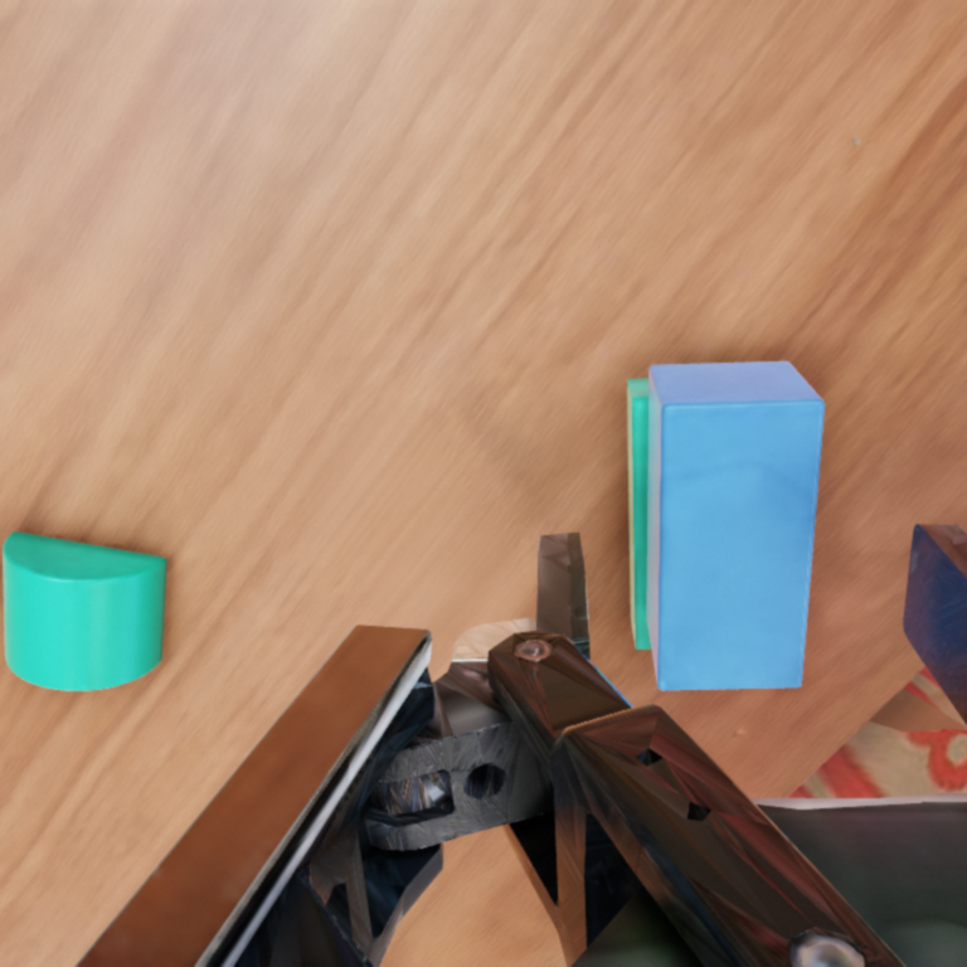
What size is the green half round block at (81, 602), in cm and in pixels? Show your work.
True size ≈ 3.4 cm
Edges: (77, 691), (85, 544)
Apparent size = √((85 - 77)² + (691 - 544)²) = 147 px
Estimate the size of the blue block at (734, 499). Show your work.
True size ≈ 6.4 cm
Edges: (733, 688), (736, 362)
Apparent size = √((736 - 733)² + (688 - 362)²) = 326 px
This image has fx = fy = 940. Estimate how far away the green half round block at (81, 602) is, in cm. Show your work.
Depth = focal length × true size / apparent size = 940 × 3.4 / 147 = 21.7 cm
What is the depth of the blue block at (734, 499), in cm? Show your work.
Depth = focal length × true size / apparent size = 940 × 6.4 / 326 = 18.5 cm
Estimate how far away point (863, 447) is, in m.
0.217
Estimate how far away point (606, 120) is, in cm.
19.1
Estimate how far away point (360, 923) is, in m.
0.099
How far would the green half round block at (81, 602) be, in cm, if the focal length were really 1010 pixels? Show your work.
Depth = focal length × true size / apparent size = 1010 × 3.4 / 147 = 23.4 cm
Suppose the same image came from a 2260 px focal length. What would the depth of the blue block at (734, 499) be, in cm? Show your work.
Depth = focal length × true size / apparent size = 2260 × 6.4 / 326 = 44.4 cm
